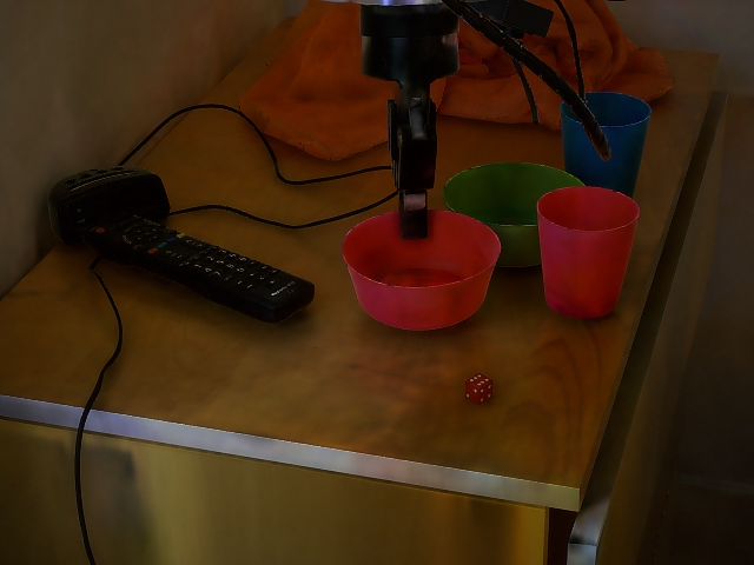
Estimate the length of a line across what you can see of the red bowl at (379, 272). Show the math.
Real size ≈ 10.8 cm
Opposite edges: (349, 274), (495, 264)
Size in the image = sqrt((495 - 349)^2 + (274 - 264)^2) = 146 px
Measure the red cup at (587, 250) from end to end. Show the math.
Real size ≈ 10.3 cm
Opposite edges: (587, 185), (587, 318)
Size in the image = 318 - 185 = 133 px
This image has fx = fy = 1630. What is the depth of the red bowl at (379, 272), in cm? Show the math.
Distance = focal length * real size / size in the image = 1630 * 10.8 / 146 = 120.6 cm
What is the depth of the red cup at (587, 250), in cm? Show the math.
Distance = focal length * real size / size in the image = 1630 * 10.3 / 133 = 126.2 cm
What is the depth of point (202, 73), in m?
1.692
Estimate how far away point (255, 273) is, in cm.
125.7
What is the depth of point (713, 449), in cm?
202.6
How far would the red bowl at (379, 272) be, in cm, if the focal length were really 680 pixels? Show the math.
Distance = focal length * real size / size in the image = 680 * 10.8 / 146 = 50.3 cm
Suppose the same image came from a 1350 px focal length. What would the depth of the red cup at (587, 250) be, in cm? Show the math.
Distance = focal length * real size / size in the image = 1350 * 10.3 / 133 = 104.5 cm
